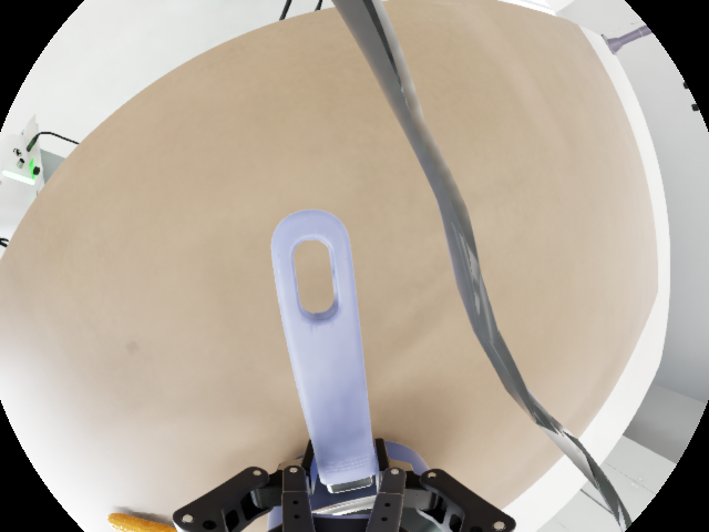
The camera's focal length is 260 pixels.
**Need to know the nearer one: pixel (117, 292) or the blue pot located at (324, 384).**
the blue pot located at (324, 384)

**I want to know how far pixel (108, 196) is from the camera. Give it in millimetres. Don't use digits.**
one hundred forty-three millimetres

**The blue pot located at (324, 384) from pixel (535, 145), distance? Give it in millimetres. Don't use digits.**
three hundred fifteen millimetres

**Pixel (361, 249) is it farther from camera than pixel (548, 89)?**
no

